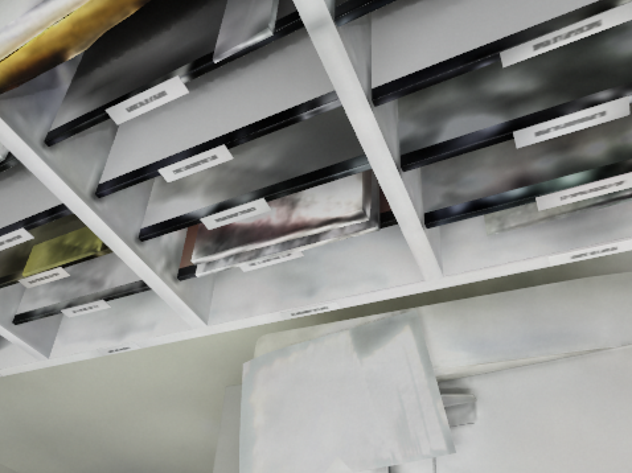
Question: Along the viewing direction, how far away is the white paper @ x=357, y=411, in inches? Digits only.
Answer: 30.6

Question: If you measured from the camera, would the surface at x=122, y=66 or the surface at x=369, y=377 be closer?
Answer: surface at x=122, y=66

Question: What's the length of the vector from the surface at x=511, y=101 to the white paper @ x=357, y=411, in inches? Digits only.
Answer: 17.9

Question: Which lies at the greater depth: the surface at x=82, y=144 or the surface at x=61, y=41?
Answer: surface at x=82, y=144

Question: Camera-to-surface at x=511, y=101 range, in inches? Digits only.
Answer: 18.2

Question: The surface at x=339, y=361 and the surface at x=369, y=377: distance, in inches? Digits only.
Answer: 2.0

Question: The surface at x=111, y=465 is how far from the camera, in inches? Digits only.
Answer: 74.2

